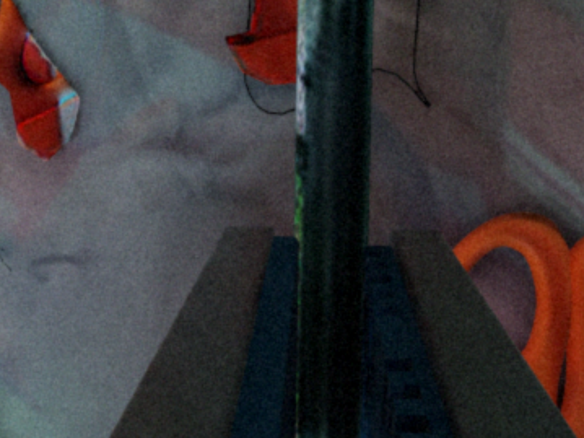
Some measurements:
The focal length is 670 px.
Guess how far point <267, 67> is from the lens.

About 18.1 cm from the camera.

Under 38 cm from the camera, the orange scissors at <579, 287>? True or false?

True.

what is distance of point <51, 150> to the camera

It's about 19.9 cm away.

